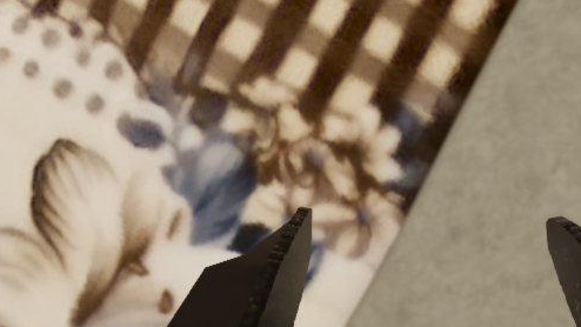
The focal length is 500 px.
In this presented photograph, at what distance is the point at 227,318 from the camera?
8.1 centimetres

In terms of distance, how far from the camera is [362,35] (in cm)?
23.0

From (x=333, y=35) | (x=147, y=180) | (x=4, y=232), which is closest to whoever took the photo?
(x=333, y=35)

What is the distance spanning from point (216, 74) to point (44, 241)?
0.394ft

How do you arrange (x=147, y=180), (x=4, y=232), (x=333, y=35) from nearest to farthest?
(x=333, y=35)
(x=147, y=180)
(x=4, y=232)

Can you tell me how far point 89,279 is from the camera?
10.70 inches

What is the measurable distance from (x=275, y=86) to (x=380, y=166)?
6.3 cm

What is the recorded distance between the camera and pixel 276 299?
0.296 ft

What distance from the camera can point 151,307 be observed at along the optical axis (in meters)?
0.261

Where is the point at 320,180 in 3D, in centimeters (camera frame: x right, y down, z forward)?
(1.6, 0.7, 23.6)

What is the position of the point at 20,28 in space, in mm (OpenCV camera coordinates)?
(-135, -72, 293)

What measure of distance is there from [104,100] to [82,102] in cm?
1.2

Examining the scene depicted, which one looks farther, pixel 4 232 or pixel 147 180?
pixel 4 232

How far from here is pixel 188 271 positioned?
0.843 ft

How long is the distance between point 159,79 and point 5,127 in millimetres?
88

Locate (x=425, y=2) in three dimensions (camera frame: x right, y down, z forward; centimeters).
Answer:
(6.4, -7.5, 22.0)

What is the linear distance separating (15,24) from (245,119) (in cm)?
13.9

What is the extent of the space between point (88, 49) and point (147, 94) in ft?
0.137

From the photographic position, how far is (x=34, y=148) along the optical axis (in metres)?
0.285

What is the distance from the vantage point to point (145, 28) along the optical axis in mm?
266

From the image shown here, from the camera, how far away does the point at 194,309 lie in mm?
84

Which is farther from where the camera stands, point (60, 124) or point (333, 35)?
point (60, 124)
